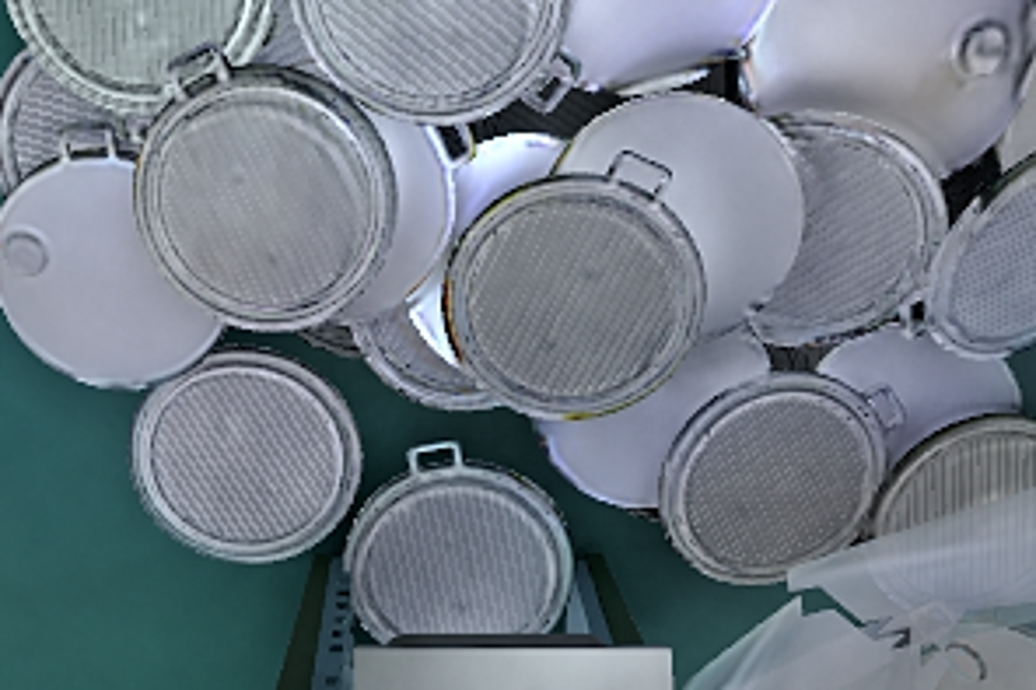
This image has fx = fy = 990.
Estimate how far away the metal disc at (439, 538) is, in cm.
17.6
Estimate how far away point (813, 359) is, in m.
0.175
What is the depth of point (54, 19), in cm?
15.3
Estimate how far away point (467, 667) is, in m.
0.084
